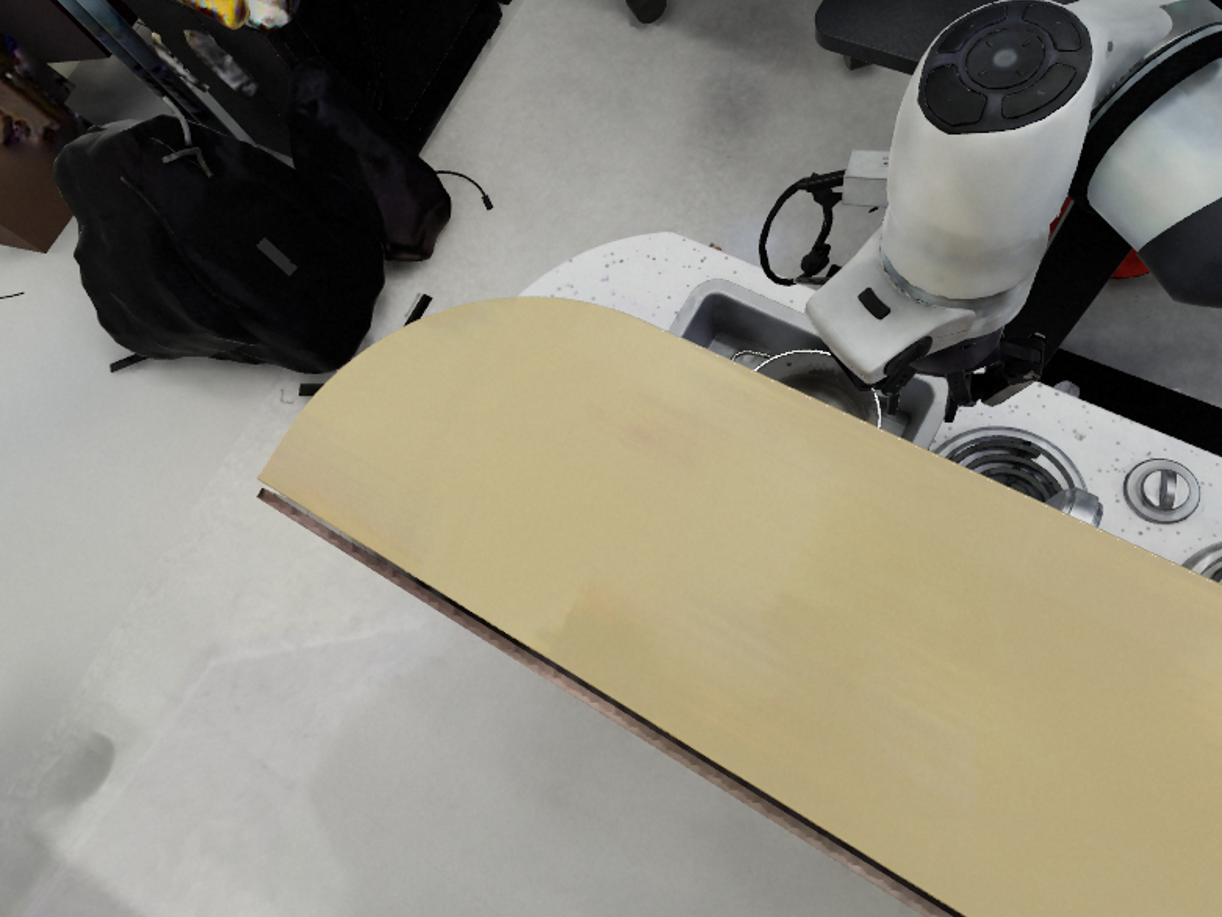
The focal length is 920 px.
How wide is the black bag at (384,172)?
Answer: ~0.16 m
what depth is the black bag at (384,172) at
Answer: ~1.46 m
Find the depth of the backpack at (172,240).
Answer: ~1.33 m
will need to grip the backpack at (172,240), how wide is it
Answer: ~0.45 m
